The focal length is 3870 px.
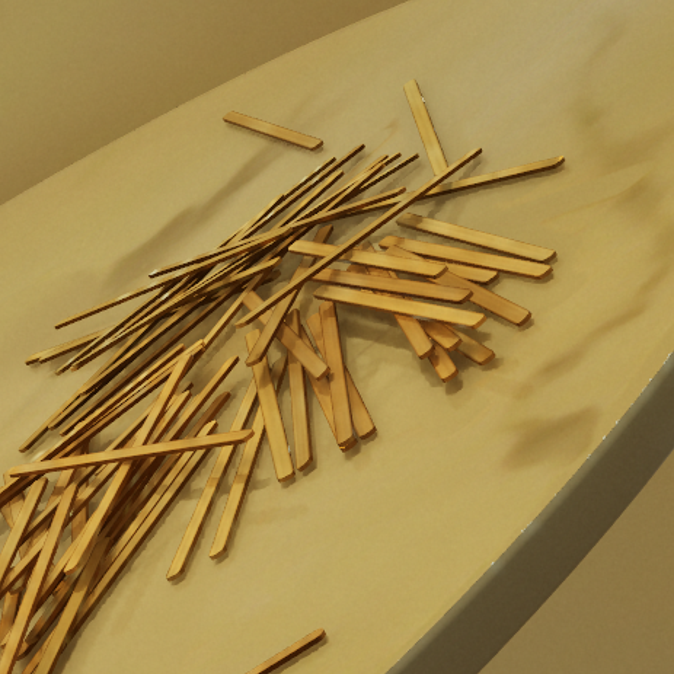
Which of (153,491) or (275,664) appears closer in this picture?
(275,664)

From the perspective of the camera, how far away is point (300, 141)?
1342 millimetres

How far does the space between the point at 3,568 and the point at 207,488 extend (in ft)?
0.204

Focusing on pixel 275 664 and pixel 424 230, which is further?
pixel 424 230

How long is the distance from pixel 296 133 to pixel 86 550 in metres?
0.345

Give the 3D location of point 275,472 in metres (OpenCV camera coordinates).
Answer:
(-0.016, 0.036, 1.030)

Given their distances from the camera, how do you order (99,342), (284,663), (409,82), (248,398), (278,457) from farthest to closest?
(409,82)
(99,342)
(248,398)
(278,457)
(284,663)

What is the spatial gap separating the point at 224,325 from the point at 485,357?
192 millimetres

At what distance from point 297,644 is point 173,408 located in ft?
0.721

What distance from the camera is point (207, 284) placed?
1.207 metres

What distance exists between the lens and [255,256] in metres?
1.212

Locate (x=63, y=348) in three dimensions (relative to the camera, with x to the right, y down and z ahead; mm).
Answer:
(-91, 4, 1280)

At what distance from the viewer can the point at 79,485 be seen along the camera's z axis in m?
1.112

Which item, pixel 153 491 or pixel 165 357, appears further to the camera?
pixel 165 357

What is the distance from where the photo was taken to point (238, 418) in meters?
1.098

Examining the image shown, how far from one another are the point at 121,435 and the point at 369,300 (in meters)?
0.093

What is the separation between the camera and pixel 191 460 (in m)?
1.089

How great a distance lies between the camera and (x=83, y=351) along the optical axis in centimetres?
123.2

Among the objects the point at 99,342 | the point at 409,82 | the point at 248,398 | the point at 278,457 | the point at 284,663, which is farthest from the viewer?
the point at 409,82

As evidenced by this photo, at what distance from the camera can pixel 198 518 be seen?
1.038 m

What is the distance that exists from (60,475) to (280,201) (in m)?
0.167

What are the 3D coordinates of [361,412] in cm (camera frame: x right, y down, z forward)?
(0.7, 2.0, 103.4)

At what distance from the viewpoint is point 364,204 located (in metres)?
1.179
